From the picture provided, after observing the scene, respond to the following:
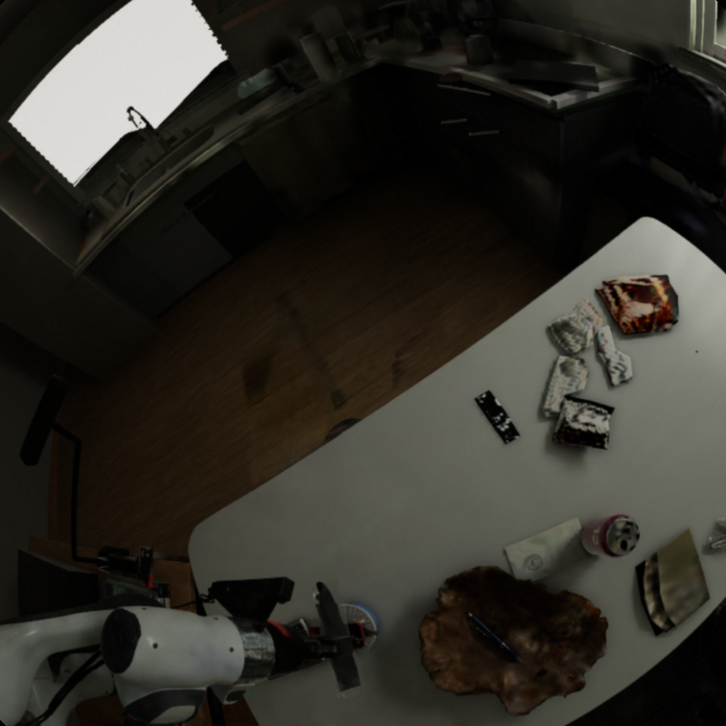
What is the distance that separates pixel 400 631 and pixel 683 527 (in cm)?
54.8

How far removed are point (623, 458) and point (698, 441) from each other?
180 millimetres

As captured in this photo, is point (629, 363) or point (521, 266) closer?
point (629, 363)

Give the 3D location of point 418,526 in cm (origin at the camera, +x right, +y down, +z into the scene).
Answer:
(10.0, 29.3, 57.7)

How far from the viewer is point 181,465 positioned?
1757 mm

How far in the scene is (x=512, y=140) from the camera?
3.540 ft

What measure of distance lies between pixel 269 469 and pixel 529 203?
5.477 feet

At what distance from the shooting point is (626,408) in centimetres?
52.5

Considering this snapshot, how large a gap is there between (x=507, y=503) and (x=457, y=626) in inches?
9.22

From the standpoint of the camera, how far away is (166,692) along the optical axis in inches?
7.45

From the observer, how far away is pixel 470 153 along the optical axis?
1.46m

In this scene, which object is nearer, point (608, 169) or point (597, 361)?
point (597, 361)

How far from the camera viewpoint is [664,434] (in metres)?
0.47

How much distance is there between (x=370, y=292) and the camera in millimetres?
1814

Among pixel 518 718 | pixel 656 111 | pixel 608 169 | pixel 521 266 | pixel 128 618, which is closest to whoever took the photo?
pixel 128 618

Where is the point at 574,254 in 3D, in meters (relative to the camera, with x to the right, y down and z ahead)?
(1.003, -0.512, 1.392)

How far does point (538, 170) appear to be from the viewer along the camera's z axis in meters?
1.06
